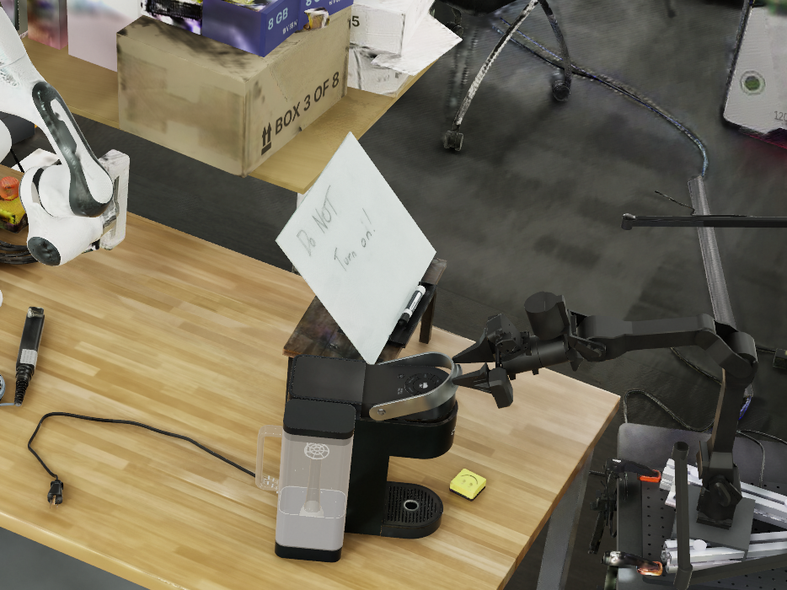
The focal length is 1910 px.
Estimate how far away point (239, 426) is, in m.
3.635
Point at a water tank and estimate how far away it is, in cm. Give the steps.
Position in the image: (323, 501)
Edges: (255, 483), (347, 492)
Apparent span = sqrt((347 - 255)^2 + (492 - 483)^2) = 92 px
Real span: about 16.2 cm
Distance = focal length * real span / apparent span = 1910 * 16.2 / 92 = 336.3 cm
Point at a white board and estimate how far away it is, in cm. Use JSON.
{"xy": [383, 245], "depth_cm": 365.2}
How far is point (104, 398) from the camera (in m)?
3.644
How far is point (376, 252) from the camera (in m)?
3.624
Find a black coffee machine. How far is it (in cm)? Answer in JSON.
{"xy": [402, 424], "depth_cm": 328.5}
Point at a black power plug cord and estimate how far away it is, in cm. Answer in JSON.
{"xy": [54, 496], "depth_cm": 338.9}
